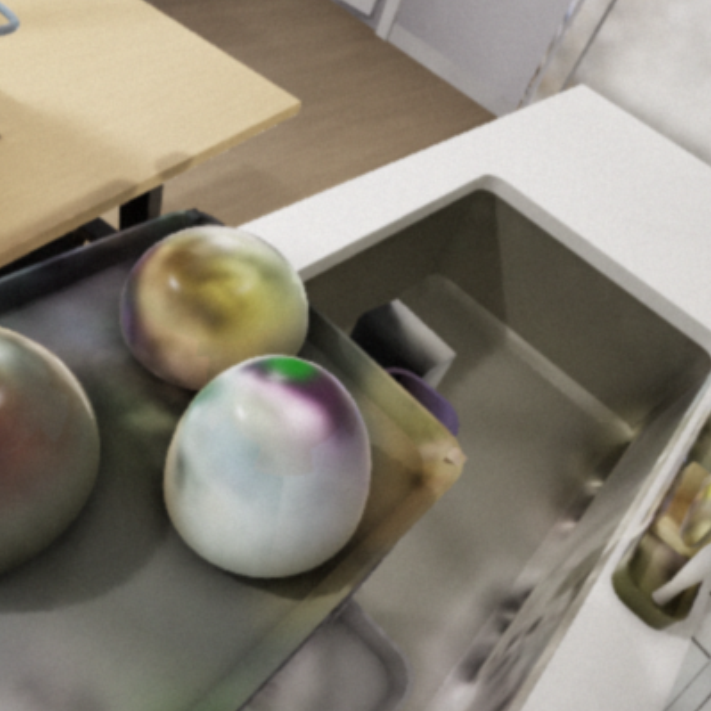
- is point 460,562 more distant from the lens than point 86,321
- yes
- Please report the distance between the lens and point 578,656. Tell me briefly.
- The distance from the camera to point 578,656 is 585 millimeters.
- What depth does the camera see point 323,565 at? Tell me briefly.
- From the viewpoint of this photo, point 323,565 is 308 millimeters away.
- How far is point 81,86 to point 40,282? Tell me briefly.
- Going straight from point 81,86 to point 40,282 covers 968 millimeters.
- What's the as-the-crow-flies distance from point 460,562 to point 323,565? Tell me briefly.
- The Euclidean distance from point 460,562 to point 323,565 measures 636 millimeters.
